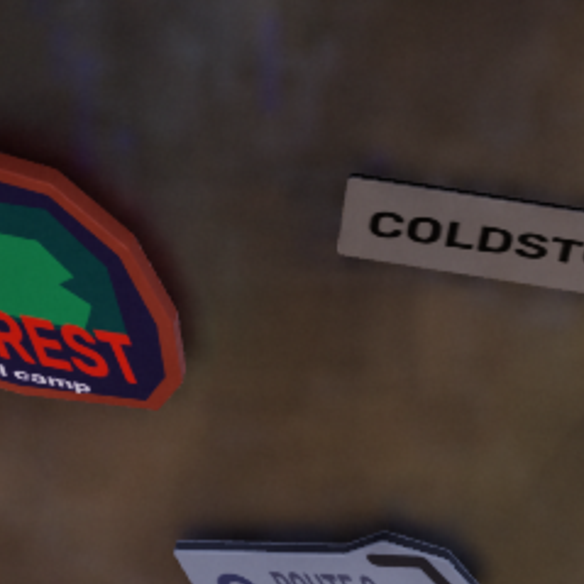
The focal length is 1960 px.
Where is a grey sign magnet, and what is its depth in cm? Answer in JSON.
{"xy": [370, 568], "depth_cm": 50.0}
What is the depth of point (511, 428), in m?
0.453
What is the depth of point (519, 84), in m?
0.368
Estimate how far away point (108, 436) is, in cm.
48.0
